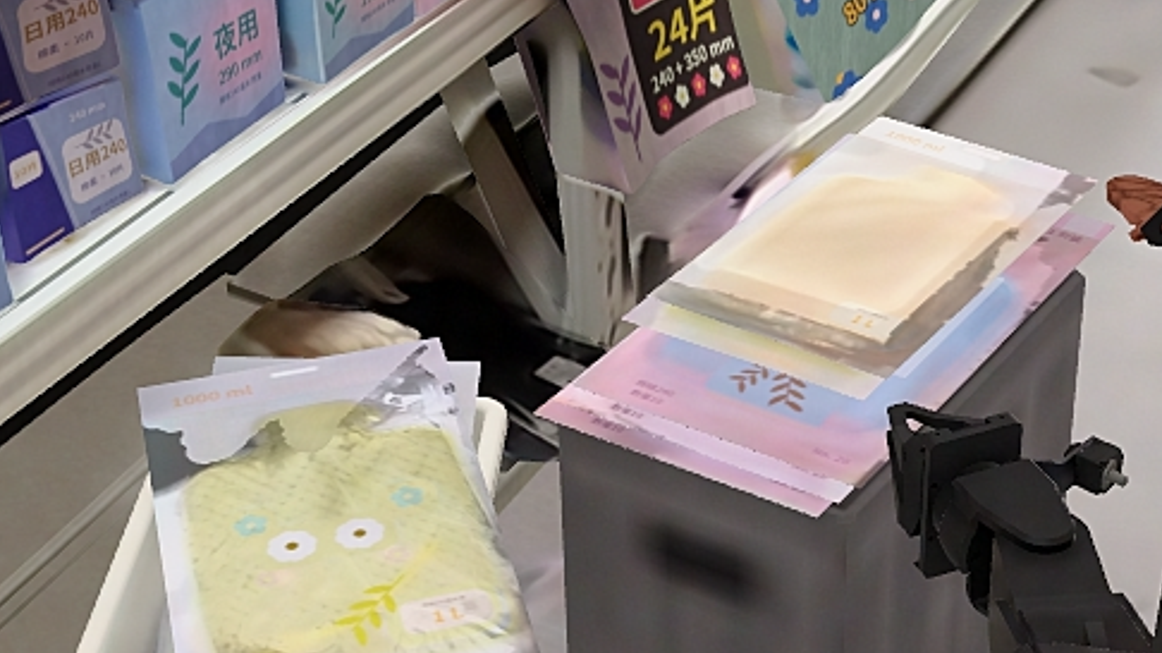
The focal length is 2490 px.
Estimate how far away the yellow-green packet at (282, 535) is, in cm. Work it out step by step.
Real size ~ 19.1 cm
Endpoints: (162, 560), (489, 493)
Size in the image = sqrt((489 - 162)**2 + (560 - 493)**2) = 334 px
Distance = focal length * real size / size in the image = 2490 * 19.1 / 334 = 142.4 cm
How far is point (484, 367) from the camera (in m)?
2.115
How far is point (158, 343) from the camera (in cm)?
221.8
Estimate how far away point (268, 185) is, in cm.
164.5
